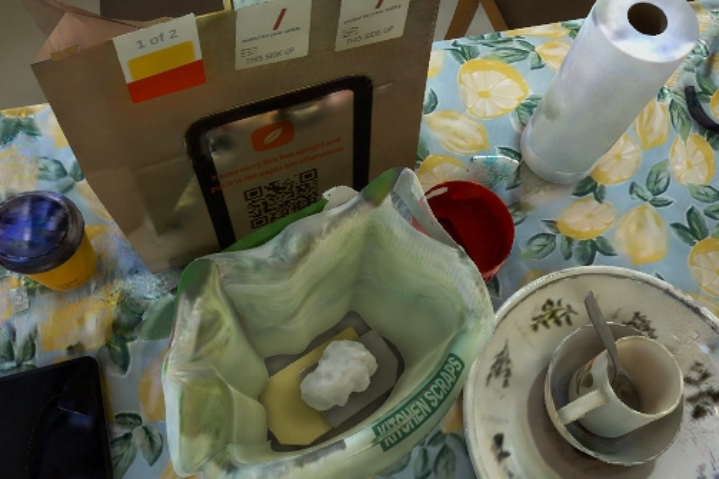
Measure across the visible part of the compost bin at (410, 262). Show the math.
Physical size ≈ 29.0 cm
Opposite edges: (167, 428), (475, 266)
Apparent size = √((475 − 167)² + (428 − 266)²) = 348 px
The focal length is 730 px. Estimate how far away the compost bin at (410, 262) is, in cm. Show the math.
Depth = focal length × physical size / apparent size = 730 × 29.0 / 348 = 60.8 cm
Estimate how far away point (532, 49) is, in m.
1.031
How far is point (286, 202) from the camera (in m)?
0.834
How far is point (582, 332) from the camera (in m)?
0.794
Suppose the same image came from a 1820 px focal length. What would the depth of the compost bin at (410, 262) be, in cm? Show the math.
Depth = focal length × physical size / apparent size = 1820 × 29.0 / 348 = 151.7 cm
